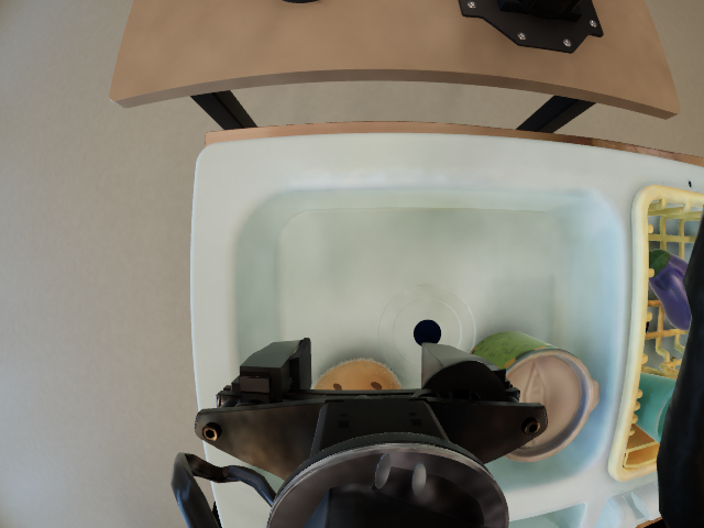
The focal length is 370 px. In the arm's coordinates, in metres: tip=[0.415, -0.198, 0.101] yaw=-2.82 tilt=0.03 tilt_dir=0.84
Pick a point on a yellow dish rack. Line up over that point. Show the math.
Yellow dish rack: pixel (635, 459)
Where the gripper would land: (365, 339)
Error right in the picture ≈ 0.174 m
Error up in the picture ≈ -0.079 m
Picture right, in the arm's axes = (cos(yaw), sin(yaw)) = (cos(-2.82), sin(-2.82)) = (-0.949, -0.316)
Picture up, in the arm's axes = (-sin(yaw), cos(yaw)) = (0.316, -0.949)
Move = error right × picture right + error up × picture up = 0.174 × (-0.949, -0.316) + (-0.079) × (0.316, -0.949) = (-0.190, 0.020) m
Goal = tip + move = (0.415, -0.198) + (-0.190, 0.020) = (0.225, -0.178) m
Distance to move = √((-0.190)² + 0.020²) = 0.191 m
Lined up already (within 0.02 m)? 0.191 ≥ 0.02, so no
